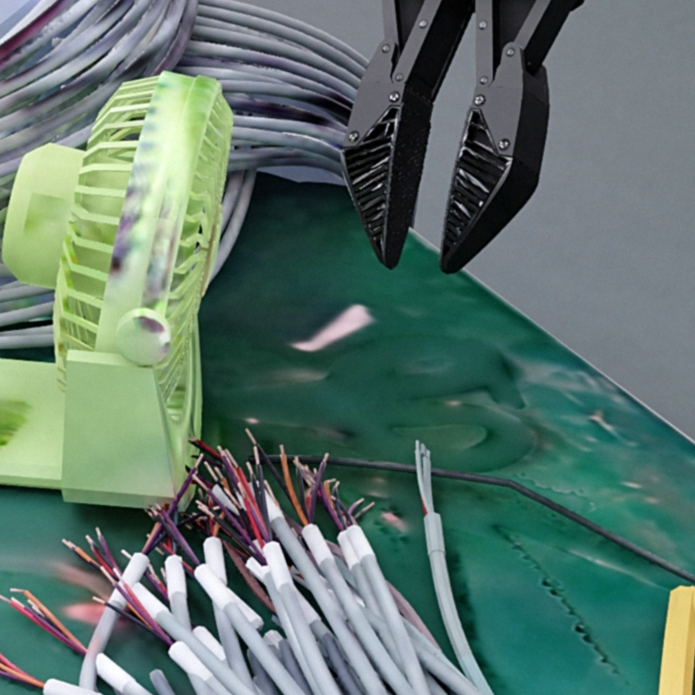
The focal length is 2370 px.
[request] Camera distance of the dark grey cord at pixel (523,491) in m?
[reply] 1.061 m.
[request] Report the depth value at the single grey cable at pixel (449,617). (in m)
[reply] 0.983 m.
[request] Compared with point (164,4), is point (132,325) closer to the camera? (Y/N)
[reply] Y.
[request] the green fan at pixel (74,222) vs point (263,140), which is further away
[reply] Point (263,140).
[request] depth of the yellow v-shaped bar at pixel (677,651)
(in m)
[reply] 0.970 m.
